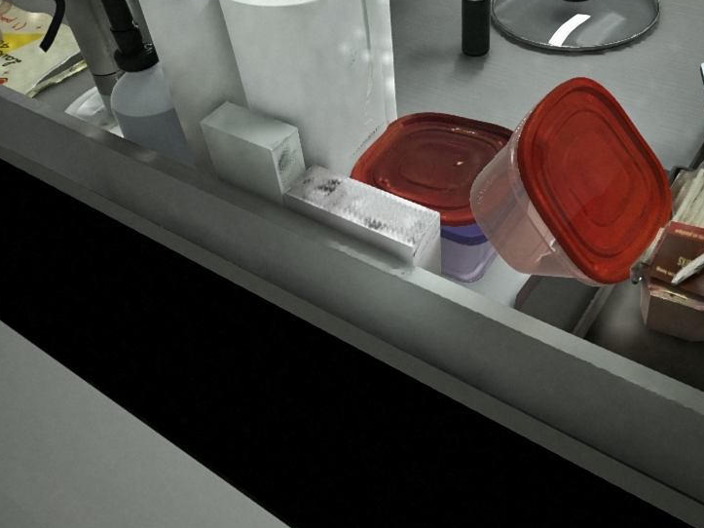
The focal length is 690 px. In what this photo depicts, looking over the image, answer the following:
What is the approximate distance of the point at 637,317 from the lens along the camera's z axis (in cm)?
59.1

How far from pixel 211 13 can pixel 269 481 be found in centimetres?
99.8

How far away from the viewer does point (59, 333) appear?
164.5cm

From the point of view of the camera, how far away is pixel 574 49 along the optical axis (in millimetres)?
946

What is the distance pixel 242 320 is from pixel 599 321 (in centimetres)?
45.8

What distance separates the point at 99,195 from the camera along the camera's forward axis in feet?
2.808

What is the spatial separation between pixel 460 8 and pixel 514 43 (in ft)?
0.445

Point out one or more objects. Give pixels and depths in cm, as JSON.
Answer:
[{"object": "white box", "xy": [398, 225], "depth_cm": 59.1}, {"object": "small spice jar", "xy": [473, 48], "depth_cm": 96.1}]

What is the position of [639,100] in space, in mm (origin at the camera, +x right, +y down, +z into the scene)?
(363, -206, 866)

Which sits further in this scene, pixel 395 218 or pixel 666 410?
pixel 395 218

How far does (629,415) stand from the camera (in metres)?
0.507

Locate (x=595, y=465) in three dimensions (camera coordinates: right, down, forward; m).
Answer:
(0.204, 0.168, 0.575)

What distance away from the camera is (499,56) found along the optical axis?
0.968 m

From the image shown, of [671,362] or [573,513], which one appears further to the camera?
[573,513]

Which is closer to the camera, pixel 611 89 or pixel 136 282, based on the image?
pixel 611 89

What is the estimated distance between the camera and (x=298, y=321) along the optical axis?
78.3cm

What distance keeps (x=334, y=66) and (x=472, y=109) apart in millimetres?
339

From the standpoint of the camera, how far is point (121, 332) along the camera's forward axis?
50.91 inches
